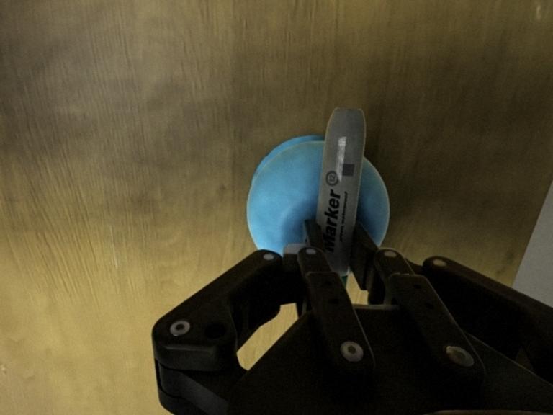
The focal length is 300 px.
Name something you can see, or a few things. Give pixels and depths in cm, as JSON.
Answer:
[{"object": "marker", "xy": [337, 163], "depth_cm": 14.5}]

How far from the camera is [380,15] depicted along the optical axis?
203 mm

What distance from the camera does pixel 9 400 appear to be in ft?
1.077

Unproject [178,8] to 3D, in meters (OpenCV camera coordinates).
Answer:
(-0.067, -0.135, 0.202)

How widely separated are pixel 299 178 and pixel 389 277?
0.266 feet

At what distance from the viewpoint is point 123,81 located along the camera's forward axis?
0.217 meters

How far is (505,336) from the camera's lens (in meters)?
0.109

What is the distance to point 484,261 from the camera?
26.9 centimetres

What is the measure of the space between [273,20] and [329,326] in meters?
0.204

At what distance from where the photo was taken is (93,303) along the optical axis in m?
0.284

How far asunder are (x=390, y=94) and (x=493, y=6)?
8.4 cm

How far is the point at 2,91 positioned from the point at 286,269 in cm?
25.5

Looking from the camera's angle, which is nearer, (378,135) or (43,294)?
(378,135)

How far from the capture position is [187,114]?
22.5 centimetres

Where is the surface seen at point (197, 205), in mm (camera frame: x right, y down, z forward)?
(-67, -2, 250)

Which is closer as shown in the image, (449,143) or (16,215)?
(449,143)

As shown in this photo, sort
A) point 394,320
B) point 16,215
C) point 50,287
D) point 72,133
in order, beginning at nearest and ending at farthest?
point 394,320
point 72,133
point 16,215
point 50,287

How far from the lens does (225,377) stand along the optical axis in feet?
0.255
